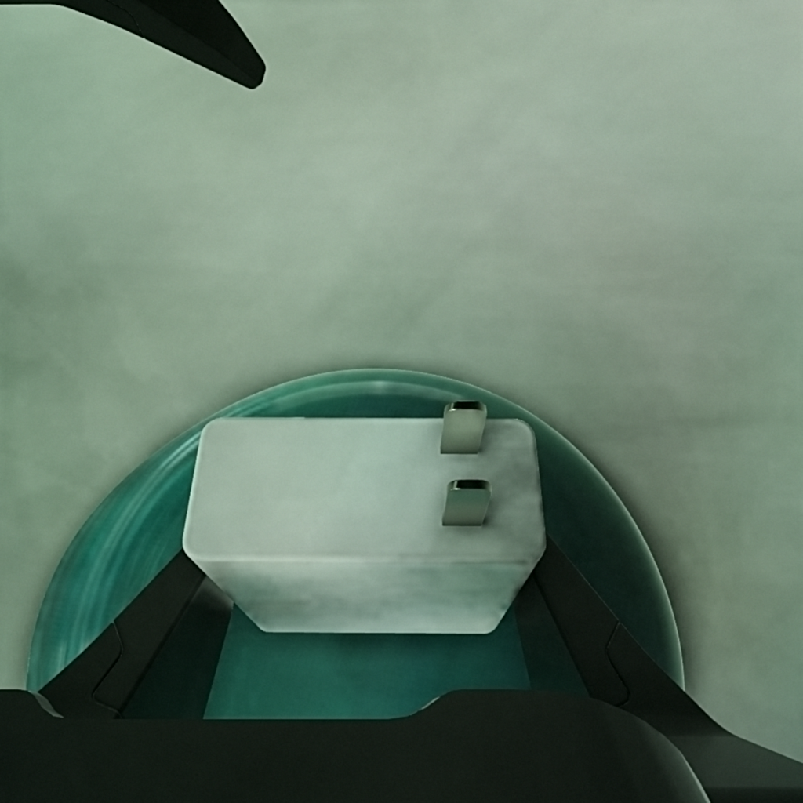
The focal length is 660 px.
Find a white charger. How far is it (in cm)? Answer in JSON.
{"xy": [366, 549], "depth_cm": 10.4}
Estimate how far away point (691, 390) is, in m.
0.23
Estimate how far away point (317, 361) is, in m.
0.24
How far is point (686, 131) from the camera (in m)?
0.30
